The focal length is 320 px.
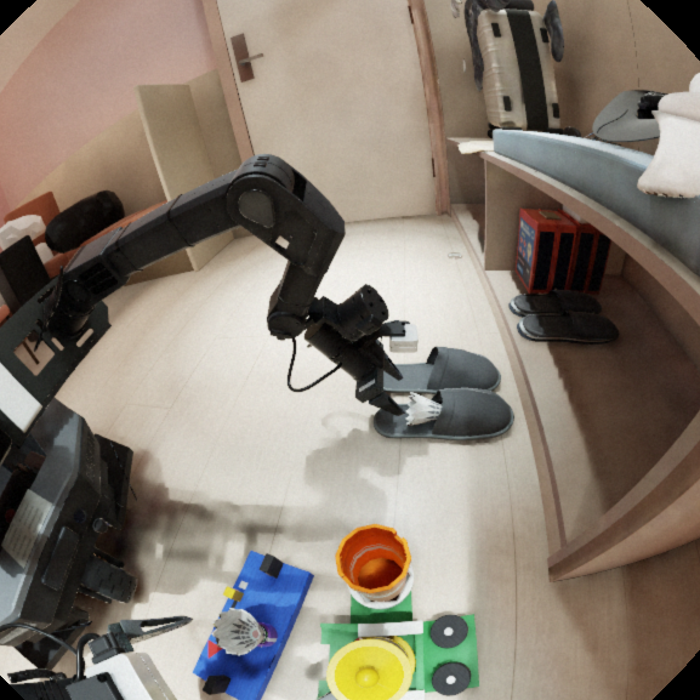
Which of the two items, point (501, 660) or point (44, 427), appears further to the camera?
point (44, 427)

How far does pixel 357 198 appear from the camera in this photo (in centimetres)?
157.1

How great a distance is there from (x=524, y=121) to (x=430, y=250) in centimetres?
65.3

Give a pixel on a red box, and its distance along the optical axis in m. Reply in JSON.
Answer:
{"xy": [546, 268], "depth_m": 0.712}

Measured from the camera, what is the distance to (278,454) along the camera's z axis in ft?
1.98

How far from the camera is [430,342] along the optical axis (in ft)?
2.60

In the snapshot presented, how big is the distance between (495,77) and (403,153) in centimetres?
68.1

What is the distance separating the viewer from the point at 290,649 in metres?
0.31

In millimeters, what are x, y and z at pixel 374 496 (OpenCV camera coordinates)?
(43, 249, 506)

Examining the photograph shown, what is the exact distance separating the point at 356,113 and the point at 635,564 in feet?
6.04

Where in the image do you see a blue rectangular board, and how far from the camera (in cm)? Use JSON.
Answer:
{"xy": [279, 590], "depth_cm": 37.0}

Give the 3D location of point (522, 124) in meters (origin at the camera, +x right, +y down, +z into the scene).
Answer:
(0.624, -0.808, 0.837)

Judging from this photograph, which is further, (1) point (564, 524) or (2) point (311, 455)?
(2) point (311, 455)

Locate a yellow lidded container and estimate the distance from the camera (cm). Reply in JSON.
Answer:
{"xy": [386, 666], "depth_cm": 17.4}

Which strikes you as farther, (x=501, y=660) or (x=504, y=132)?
(x=504, y=132)

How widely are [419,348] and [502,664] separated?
68.5cm

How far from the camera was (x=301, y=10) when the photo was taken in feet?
2.94

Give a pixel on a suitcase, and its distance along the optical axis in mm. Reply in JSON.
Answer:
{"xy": [521, 80], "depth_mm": 724}

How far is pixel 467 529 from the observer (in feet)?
1.41

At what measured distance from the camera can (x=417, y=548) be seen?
422 millimetres

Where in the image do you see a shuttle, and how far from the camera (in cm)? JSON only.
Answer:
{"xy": [420, 407], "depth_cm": 56.1}

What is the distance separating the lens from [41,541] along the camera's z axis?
0.714 ft
